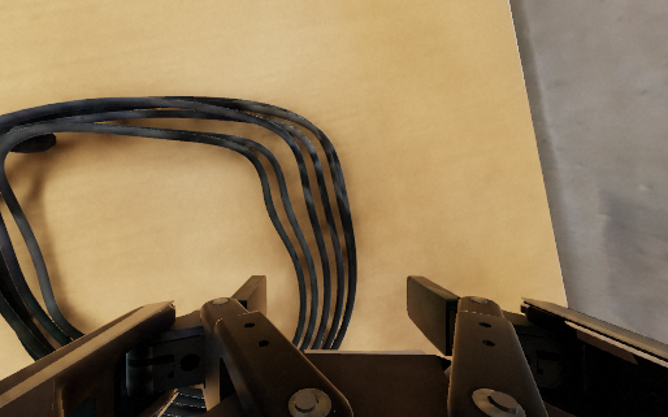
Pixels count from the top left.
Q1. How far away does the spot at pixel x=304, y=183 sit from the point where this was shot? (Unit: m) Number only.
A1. 0.140

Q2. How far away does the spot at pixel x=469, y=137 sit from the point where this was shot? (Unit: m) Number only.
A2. 0.191

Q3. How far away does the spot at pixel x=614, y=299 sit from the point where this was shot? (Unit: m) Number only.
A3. 0.185

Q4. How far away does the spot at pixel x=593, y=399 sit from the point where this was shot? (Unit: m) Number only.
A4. 0.076

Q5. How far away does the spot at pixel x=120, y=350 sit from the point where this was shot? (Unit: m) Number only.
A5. 0.054

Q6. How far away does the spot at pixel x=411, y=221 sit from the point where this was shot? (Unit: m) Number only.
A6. 0.184

